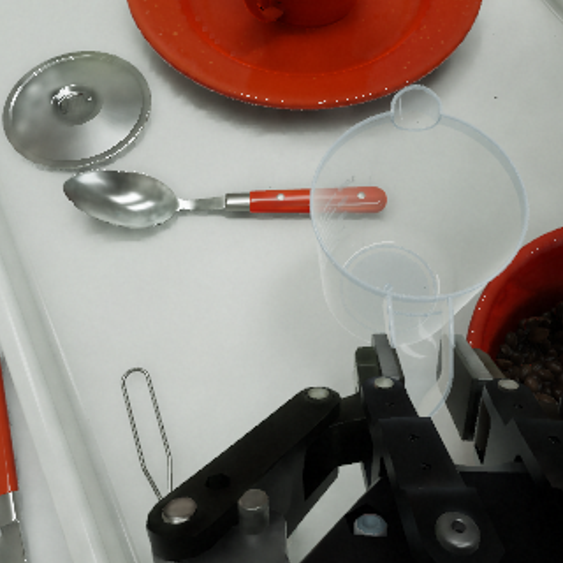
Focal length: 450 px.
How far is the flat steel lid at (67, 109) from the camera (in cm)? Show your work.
True size ≈ 10.0 cm
Endpoints: (3, 109), (151, 109)
Size in the image = 151 - 3 = 148 px
Distance = focal length · true size / size in the image = 450 · 10.0 / 148 = 30.4 cm
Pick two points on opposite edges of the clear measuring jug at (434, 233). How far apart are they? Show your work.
True size ≈ 9.8 cm
Endpoints: (336, 318), (515, 165)
Size in the image = √((515 - 336)² + (318 - 165)²) = 235 px
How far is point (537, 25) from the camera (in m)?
0.338
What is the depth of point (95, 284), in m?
0.273
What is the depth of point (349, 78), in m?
0.299
